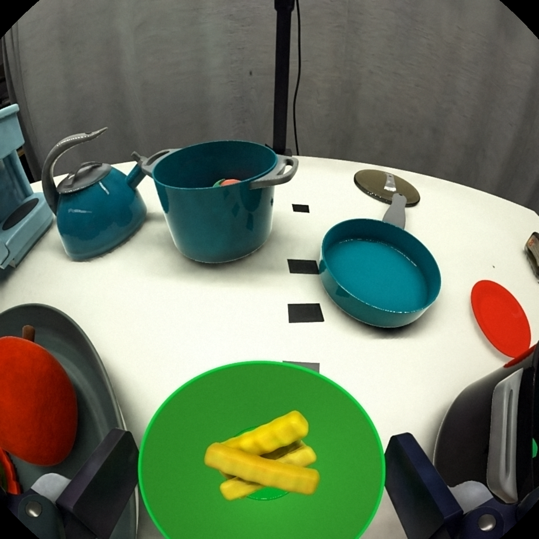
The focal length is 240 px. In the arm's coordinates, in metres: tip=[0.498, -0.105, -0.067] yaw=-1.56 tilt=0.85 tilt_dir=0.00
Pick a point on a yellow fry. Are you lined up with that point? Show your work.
Yellow fry: pixel (237, 460)
Going straight down, the gripper lands at: (261, 442)
Error right in the image ≈ -0.011 m
Error up in the image ≈ -0.009 m
Image right, in the arm's axes = (cos(yaw), sin(yaw)) = (cos(-1.56), sin(-1.56)) = (0.011, -1.000)
Image up, in the arm's axes = (-sin(yaw), cos(yaw)) = (1.000, 0.011)
Move = error right × image right + error up × image up = -0.011 × (0.011, -1.000) + (-0.009) × (1.000, 0.011) = (-0.009, 0.011) m
Target = tip + move = (0.498, -0.105) + (-0.009, 0.011) = (0.489, -0.094) m
Distance to move = √((-0.009)² + 0.011²) = 0.014 m
Lined up (within 0.02 m)? 0.014 < 0.02, so yes
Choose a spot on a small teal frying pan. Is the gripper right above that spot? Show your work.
Small teal frying pan: pixel (385, 269)
Going straight down, the gripper lands at: (261, 442)
Error right in the image ≈ 0.116 m
Error up in the image ≈ 0.143 m
Image right, in the arm's axes = (cos(yaw), sin(yaw)) = (cos(-1.56), sin(-1.56)) = (0.011, -1.000)
Image up, in the arm's axes = (-sin(yaw), cos(yaw)) = (1.000, 0.011)
Move = error right × image right + error up × image up = 0.116 × (0.011, -1.000) + 0.143 × (1.000, 0.011) = (0.144, -0.114) m
Target = tip + move = (0.498, -0.105) + (0.144, -0.114) = (0.642, -0.219) m
Distance to move = √(0.144² + (-0.114)²) = 0.184 m
Lined up (within 0.02 m)? 0.184 ≥ 0.02, so no
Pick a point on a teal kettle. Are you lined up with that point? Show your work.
Teal kettle: pixel (106, 214)
Going straight down, the gripper lands at: (261, 442)
Error right in the image ≈ -0.169 m
Error up in the image ≈ 0.185 m
Image right, in the arm's axes = (cos(yaw), sin(yaw)) = (cos(-1.56), sin(-1.56)) = (0.011, -1.000)
Image up, in the arm's axes = (-sin(yaw), cos(yaw)) = (1.000, 0.011)
Move = error right × image right + error up × image up = -0.169 × (0.011, -1.000) + 0.185 × (1.000, 0.011) = (0.183, 0.171) m
Target = tip + move = (0.498, -0.105) + (0.183, 0.171) = (0.681, 0.066) m
Distance to move = √(0.183² + 0.171²) = 0.250 m
Lined up (within 0.02 m)? 0.250 ≥ 0.02, so no
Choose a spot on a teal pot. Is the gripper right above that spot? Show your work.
Teal pot: pixel (225, 237)
Going straight down, the gripper lands at: (261, 442)
Error right in the image ≈ -0.032 m
Error up in the image ≈ 0.149 m
Image right, in the arm's axes = (cos(yaw), sin(yaw)) = (cos(-1.56), sin(-1.56)) = (0.011, -1.000)
Image up, in the arm's axes = (-sin(yaw), cos(yaw)) = (1.000, 0.011)
Move = error right × image right + error up × image up = -0.032 × (0.011, -1.000) + 0.149 × (1.000, 0.011) = (0.149, 0.034) m
Target = tip + move = (0.498, -0.105) + (0.149, 0.034) = (0.647, -0.071) m
Distance to move = √(0.149² + 0.034²) = 0.153 m
Lined up (within 0.02 m)? 0.153 ≥ 0.02, so no
